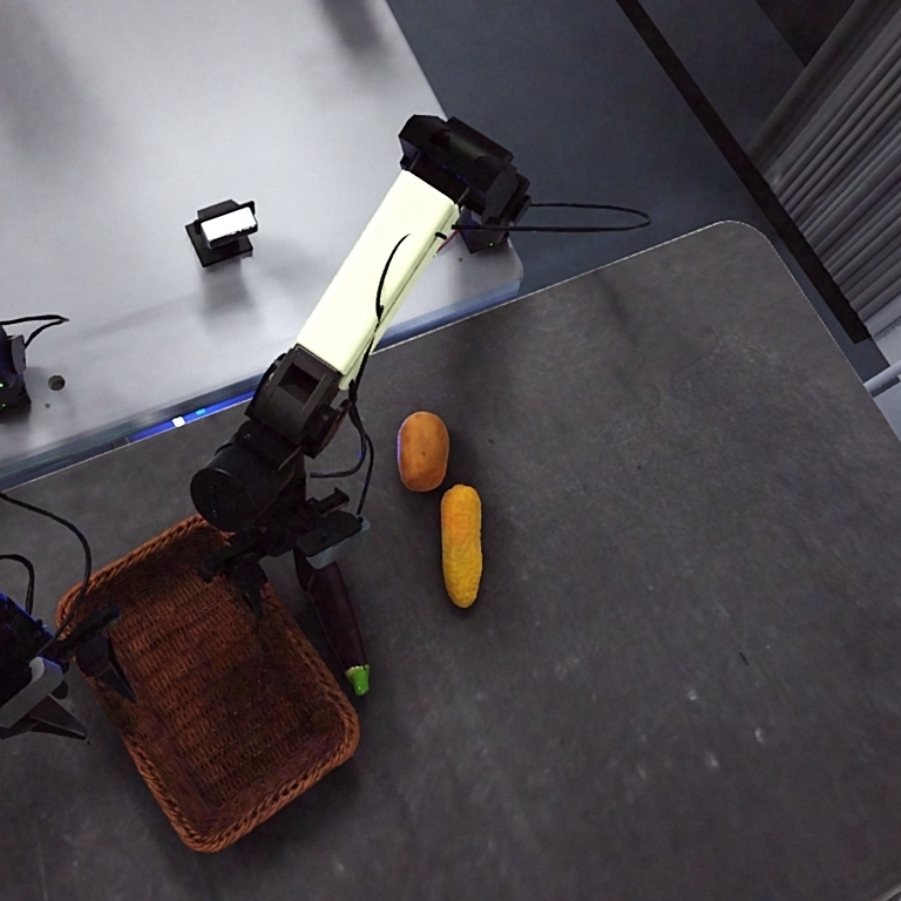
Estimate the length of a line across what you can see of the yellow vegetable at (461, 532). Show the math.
Actual span ≈ 13.4 cm
Edges: (460, 484), (463, 607)
Span in the image = √((463 − 460)² + (607 − 484)²) = 123 px
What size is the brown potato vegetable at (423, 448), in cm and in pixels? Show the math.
Actual span ≈ 9.0 cm
Edges: (423, 412), (423, 491)
Span in the image = 491 − 412 = 79 px
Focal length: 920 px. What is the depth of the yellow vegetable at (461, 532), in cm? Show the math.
Distance from the camera = focal length × actual span / span in the image = 920 × 13.4 / 123 = 100.2 cm
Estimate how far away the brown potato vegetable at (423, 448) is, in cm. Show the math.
Distance from the camera = focal length × actual span / span in the image = 920 × 9.0 / 79 = 104.8 cm
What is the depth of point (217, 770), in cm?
92.0
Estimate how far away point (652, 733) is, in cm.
99.4
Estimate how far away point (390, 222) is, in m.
0.732
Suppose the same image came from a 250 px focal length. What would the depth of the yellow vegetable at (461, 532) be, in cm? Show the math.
Distance from the camera = focal length × actual span / span in the image = 250 × 13.4 / 123 = 27.2 cm
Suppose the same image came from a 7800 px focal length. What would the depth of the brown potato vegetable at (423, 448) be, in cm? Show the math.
Distance from the camera = focal length × actual span / span in the image = 7800 × 9.0 / 79 = 888.6 cm
